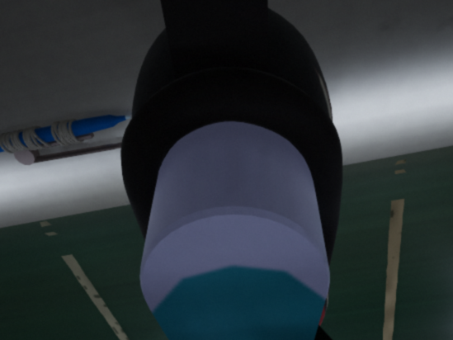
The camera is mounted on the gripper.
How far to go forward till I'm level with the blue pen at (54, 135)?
around 9.7 centimeters
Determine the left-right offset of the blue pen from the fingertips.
left: 11.9 centimeters
